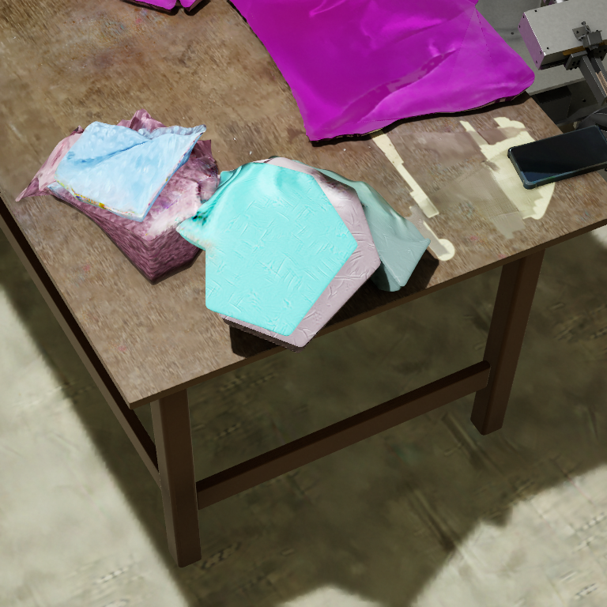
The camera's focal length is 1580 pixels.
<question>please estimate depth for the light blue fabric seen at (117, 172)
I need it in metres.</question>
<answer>~2.37 m</answer>
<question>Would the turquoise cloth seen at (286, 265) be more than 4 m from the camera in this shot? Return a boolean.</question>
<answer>false</answer>
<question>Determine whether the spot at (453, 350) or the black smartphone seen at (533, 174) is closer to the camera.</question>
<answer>the black smartphone seen at (533, 174)</answer>
